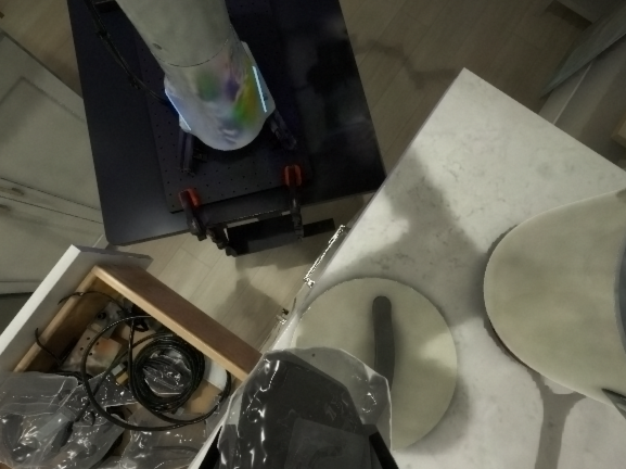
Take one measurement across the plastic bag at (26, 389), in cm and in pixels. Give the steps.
Real size ≈ 7.0 cm
Opposite edges: (24, 372), (31, 415)
Size in the image = √((31 - 24)² + (415 - 372)²) = 44 px
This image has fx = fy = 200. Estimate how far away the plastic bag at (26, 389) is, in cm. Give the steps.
Distance = focal length × real size / size in the image = 200 × 7.0 / 44 = 31.8 cm
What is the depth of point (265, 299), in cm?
118.4
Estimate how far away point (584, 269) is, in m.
0.148
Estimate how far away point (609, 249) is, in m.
0.139
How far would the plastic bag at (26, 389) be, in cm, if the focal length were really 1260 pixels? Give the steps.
Distance = focal length × real size / size in the image = 1260 × 7.0 / 44 = 200.5 cm
